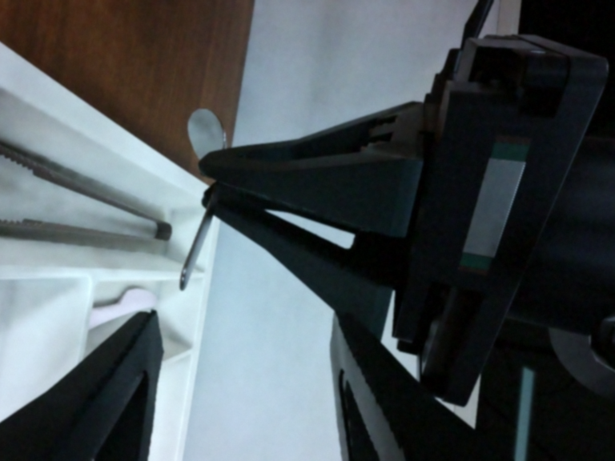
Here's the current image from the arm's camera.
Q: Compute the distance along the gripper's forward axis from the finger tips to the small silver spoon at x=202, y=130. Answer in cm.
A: 13.0 centimetres
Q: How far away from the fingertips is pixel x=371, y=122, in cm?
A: 8.7 centimetres
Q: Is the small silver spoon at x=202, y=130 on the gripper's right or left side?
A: Left
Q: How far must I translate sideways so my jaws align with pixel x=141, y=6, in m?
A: 0.095 metres to the left
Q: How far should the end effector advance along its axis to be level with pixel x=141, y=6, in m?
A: 0.322 metres
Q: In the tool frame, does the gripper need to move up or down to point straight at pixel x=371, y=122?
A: Up
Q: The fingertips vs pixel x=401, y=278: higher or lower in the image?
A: Lower
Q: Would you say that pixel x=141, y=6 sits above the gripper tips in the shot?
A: Yes
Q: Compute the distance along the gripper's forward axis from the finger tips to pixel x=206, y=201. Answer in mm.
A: 61 millimetres
